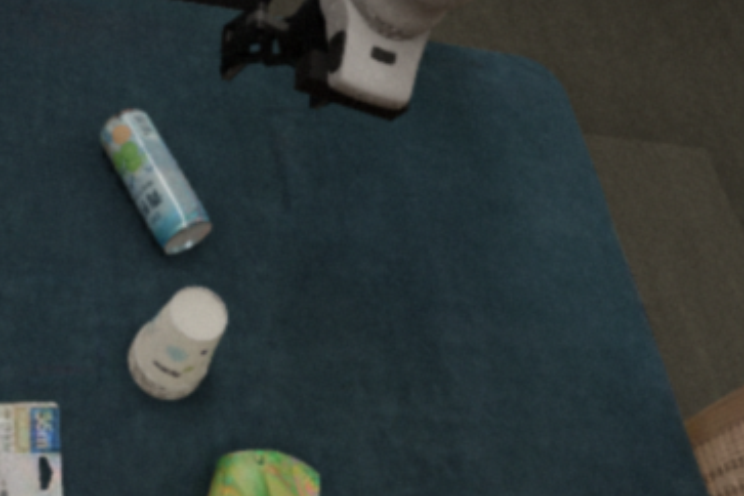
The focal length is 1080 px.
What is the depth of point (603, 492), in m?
1.097
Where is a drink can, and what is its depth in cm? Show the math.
Position in the image: (148, 189)
Opposite edges: (114, 115), (193, 245)
Size in the image = sqrt((193 - 114)**2 + (245 - 115)**2) = 152 px
Physical size ~ 15.4 cm
Distance = focal length * physical size / size in the image = 1080 * 15.4 / 152 = 109.4 cm
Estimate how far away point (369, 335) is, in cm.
111.1
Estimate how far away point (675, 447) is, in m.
1.163
